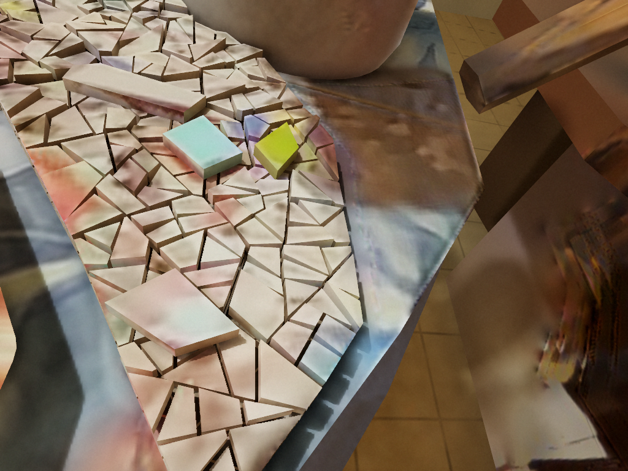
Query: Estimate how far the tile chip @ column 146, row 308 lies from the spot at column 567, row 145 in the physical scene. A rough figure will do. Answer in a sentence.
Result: distance from the spot at column 567, row 145 to the tile chip @ column 146, row 308 is roughly 128 centimeters
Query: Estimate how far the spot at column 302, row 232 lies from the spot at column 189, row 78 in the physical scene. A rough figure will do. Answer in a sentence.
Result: distance from the spot at column 189, row 78 to the spot at column 302, row 232 is roughly 7 centimeters
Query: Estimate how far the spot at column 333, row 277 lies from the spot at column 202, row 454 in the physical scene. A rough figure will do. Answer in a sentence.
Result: distance from the spot at column 202, row 454 to the spot at column 333, row 277 is roughly 4 centimeters
